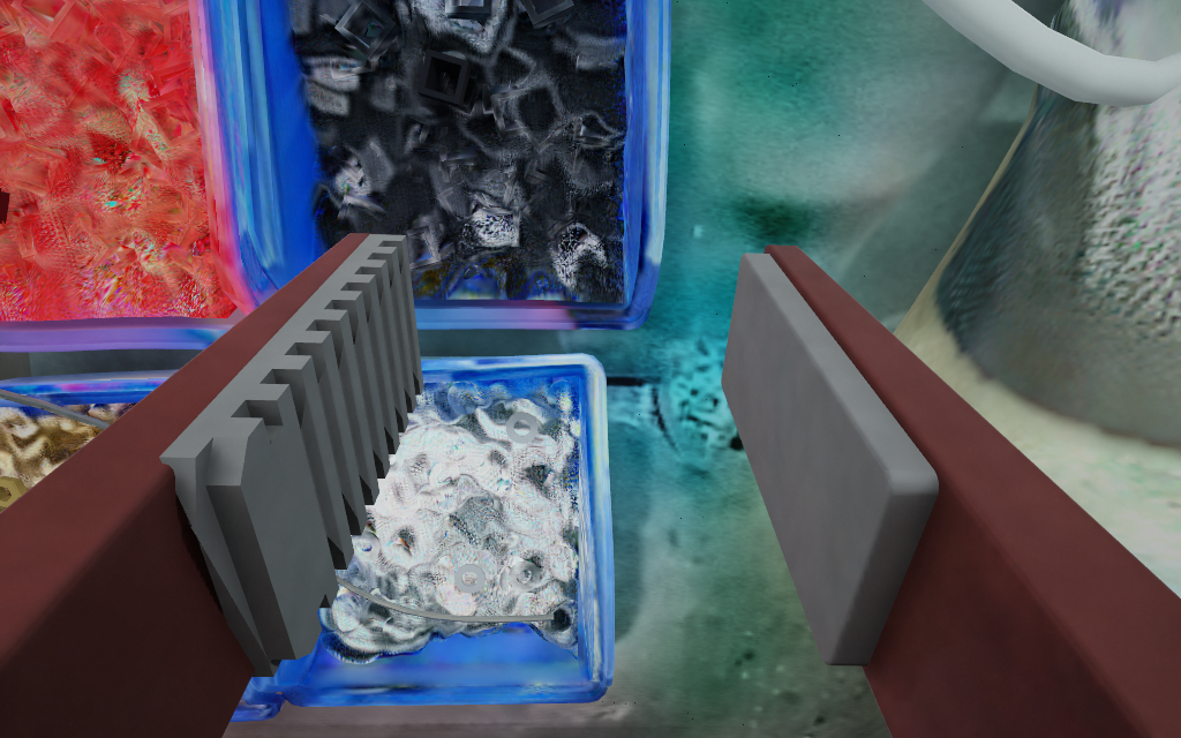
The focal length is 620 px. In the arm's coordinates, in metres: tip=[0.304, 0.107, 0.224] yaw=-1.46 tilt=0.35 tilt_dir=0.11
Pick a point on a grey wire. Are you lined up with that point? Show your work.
Grey wire: pixel (377, 601)
Going straight down, the gripper lands at: (575, 283)
Offset right in the picture ≈ -0.070 m
Offset up in the picture ≈ -0.118 m
Picture right, in the arm's axes = (cos(yaw), sin(yaw)) = (cos(-1.46), sin(-1.46)) = (0.111, -0.994)
Picture up, in the arm's axes = (-sin(yaw), cos(yaw)) = (0.994, 0.111)
Move = offset right * picture right + offset up * picture up = -0.070 * (0.111, -0.994) + (-0.118) * (0.994, 0.111) = (-0.125, 0.056) m
Target = tip + move = (0.304, 0.107) + (-0.125, 0.056) = (0.179, 0.163) m
Length of the move = sqrt((-0.125)^2 + 0.056^2) = 0.137 m
Lined up (within 0.02 m)? 0.137 >= 0.02, so no
